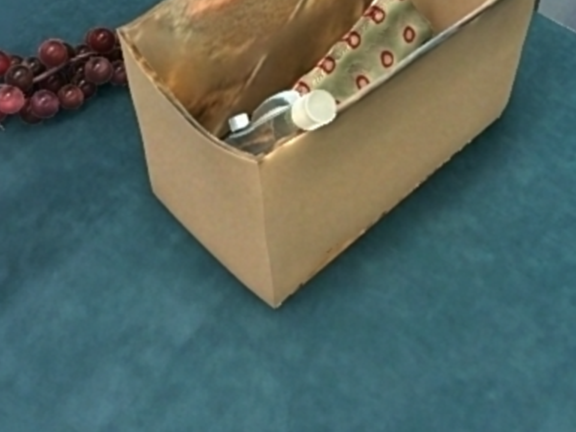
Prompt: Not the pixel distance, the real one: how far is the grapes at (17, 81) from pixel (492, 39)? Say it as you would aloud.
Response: Three hundred forty millimetres

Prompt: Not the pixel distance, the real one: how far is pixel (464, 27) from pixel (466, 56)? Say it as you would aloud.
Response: Forty-three millimetres

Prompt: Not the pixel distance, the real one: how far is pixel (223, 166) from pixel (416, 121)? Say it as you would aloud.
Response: One hundred forty-eight millimetres

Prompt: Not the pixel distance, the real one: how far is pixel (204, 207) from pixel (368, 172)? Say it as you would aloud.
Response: One hundred seven millimetres

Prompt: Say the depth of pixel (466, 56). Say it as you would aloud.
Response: Six hundred seventy-two millimetres

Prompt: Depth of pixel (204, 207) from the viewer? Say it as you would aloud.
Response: Six hundred ninety-three millimetres

